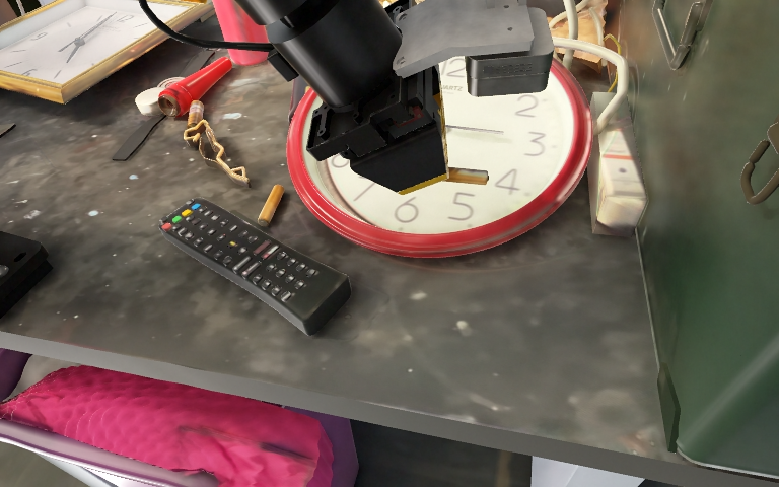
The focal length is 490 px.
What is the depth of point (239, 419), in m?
0.447
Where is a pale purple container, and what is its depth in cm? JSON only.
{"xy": [116, 466], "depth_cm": 43.7}
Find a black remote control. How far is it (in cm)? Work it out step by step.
Location: (264, 271)
Edge pixels: (237, 284), (270, 236)
Span in the image = sqrt((270 - 237)^2 + (284 - 236)^2) = 58 px
Physical span ≈ 4.5 cm
Depth = focal length * physical span / span in the image = 490 * 4.5 / 58 = 38.0 cm
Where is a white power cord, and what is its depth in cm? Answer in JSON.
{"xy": [596, 49], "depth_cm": 45.7}
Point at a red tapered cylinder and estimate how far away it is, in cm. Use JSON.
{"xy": [189, 89], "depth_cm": 55.6}
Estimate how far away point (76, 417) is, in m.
0.462
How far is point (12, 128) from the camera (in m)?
0.569
